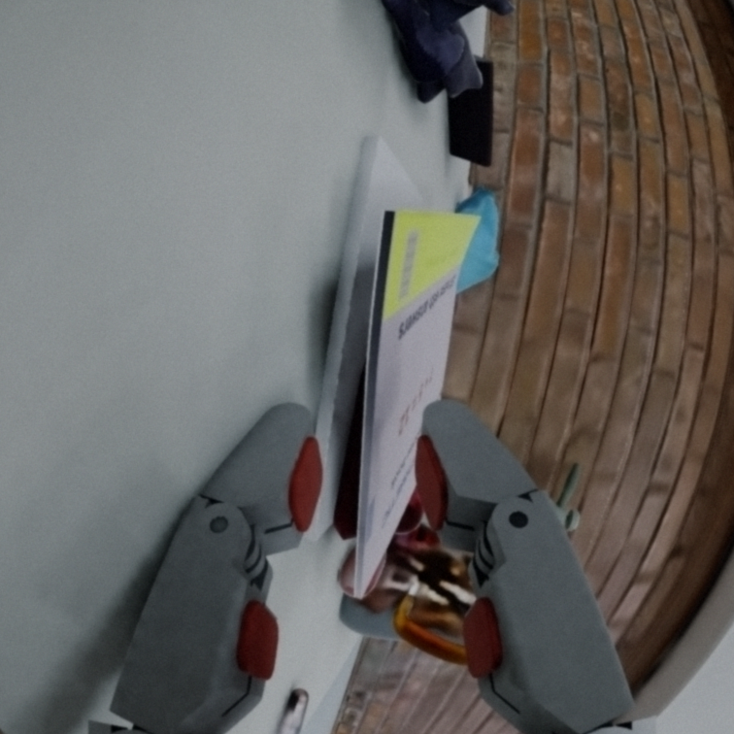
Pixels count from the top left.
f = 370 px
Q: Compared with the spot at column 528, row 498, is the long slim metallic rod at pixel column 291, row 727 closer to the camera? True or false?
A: False.
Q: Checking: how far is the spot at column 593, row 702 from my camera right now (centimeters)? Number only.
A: 4.7
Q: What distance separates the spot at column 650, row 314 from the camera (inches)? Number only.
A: 18.8
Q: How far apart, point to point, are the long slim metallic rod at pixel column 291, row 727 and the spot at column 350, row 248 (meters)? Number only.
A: 0.398
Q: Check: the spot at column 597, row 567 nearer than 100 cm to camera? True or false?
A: True.
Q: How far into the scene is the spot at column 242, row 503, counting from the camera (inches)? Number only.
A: 4.0
